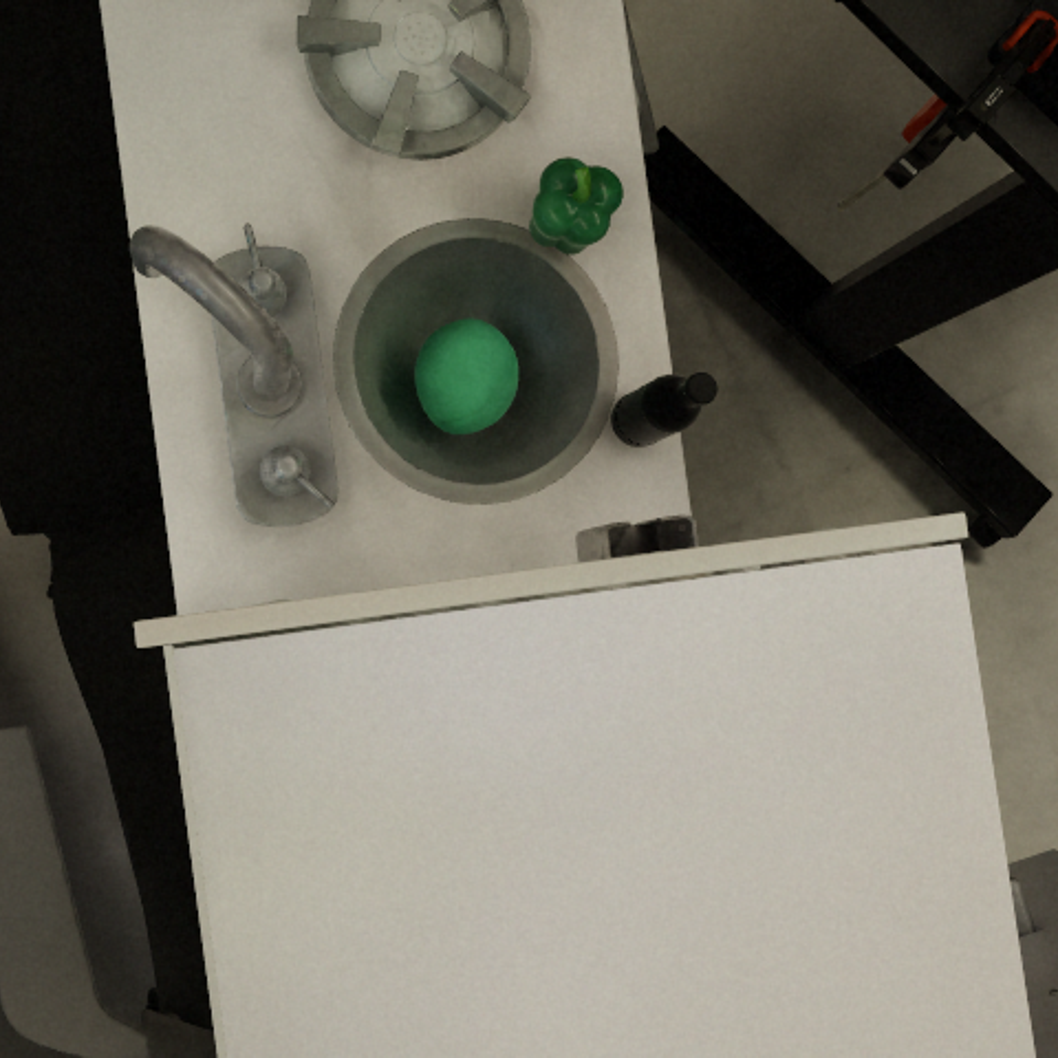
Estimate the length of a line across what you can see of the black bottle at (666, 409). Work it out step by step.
Real span ≈ 3.0 cm
Endpoints: (652, 381), (677, 431)
Span in the image = √((677 − 652)² + (431 − 381)²) = 56 px
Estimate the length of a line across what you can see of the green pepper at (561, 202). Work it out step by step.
Real span ≈ 4.3 cm
Endpoints: (535, 194), (610, 218)
Span in the image = √((610 − 535)² + (218 − 194)²) = 79 px
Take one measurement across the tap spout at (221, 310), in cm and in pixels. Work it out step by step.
Real span ≈ 10.5 cm
Endpoints: (139, 227), (288, 379)
Span in the image = √((288 − 139)² + (379 − 227)²) = 213 px
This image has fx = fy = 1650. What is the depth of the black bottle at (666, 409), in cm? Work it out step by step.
Distance from the camera = focal length × real span / span in the image = 1650 × 3.0 / 56 = 88.4 cm
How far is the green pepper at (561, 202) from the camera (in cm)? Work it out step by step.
Distance from the camera = focal length × real span / span in the image = 1650 × 4.3 / 79 = 89.8 cm
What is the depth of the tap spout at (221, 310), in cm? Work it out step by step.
Distance from the camera = focal length × real span / span in the image = 1650 × 10.5 / 213 = 81.3 cm
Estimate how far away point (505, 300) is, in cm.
99.9
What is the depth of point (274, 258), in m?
0.922
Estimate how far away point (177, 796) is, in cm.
133.5
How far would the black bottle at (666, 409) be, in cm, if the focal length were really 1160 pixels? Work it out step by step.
Distance from the camera = focal length × real span / span in the image = 1160 × 3.0 / 56 = 62.1 cm
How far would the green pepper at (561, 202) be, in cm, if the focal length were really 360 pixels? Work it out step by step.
Distance from the camera = focal length × real span / span in the image = 360 × 4.3 / 79 = 19.6 cm
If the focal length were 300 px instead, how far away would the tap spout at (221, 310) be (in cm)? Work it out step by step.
Distance from the camera = focal length × real span / span in the image = 300 × 10.5 / 213 = 14.8 cm
